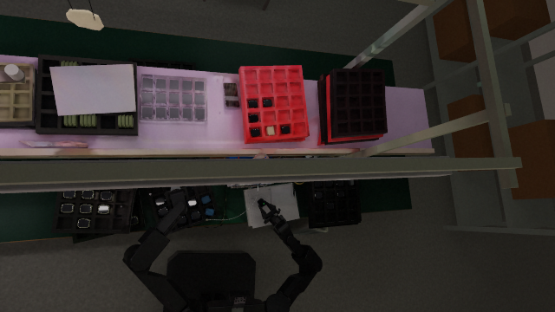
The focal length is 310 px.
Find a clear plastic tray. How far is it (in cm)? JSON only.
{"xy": [186, 103], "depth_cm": 150.8}
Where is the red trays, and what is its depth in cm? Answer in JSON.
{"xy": [281, 78], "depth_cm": 164.2}
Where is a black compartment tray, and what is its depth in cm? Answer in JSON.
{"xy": [354, 114], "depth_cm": 157.0}
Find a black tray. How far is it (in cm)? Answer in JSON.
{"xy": [53, 124], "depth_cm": 129.7}
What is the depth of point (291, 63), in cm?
203.2
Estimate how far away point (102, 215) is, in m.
1.426
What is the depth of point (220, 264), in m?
2.178
